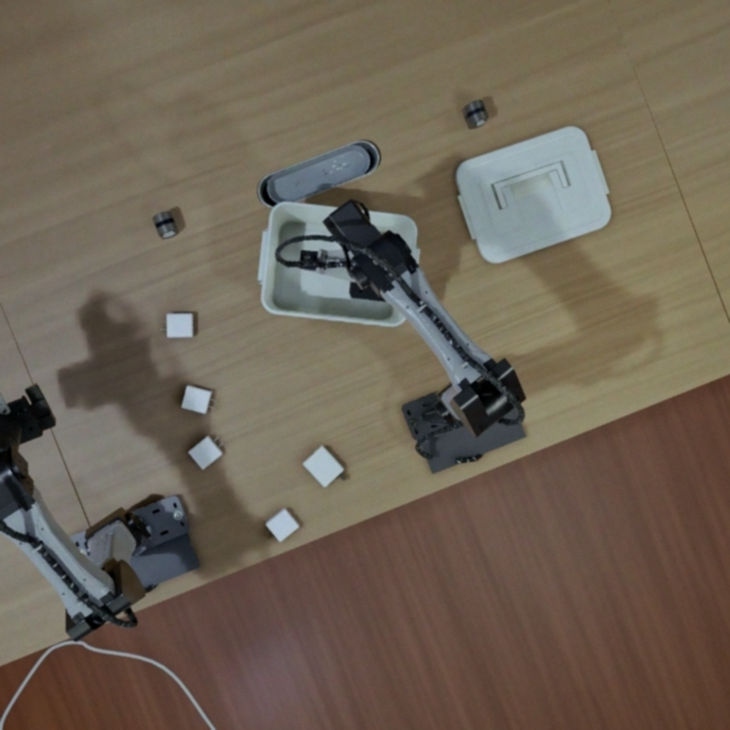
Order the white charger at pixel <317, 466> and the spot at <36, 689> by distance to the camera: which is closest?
white charger at pixel <317, 466>
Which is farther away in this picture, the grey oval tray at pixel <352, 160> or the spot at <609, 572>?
spot at <609, 572>
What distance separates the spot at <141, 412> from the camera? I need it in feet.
6.3
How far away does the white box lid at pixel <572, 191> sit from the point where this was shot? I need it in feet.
6.4
